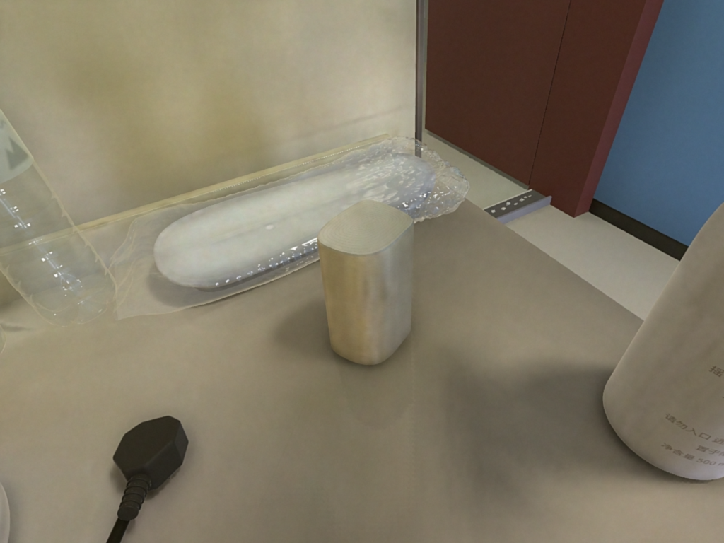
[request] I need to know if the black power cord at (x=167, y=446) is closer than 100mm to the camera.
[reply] no
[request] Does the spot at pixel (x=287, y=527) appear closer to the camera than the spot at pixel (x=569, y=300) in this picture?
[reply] yes
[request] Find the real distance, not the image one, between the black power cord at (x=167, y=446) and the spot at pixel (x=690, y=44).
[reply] 1696mm
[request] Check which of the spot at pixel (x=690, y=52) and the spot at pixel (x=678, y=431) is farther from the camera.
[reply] the spot at pixel (x=690, y=52)
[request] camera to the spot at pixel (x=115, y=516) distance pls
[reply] 219mm
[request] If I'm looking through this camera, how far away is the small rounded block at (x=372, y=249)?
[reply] 215mm
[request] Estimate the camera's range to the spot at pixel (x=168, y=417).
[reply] 241mm
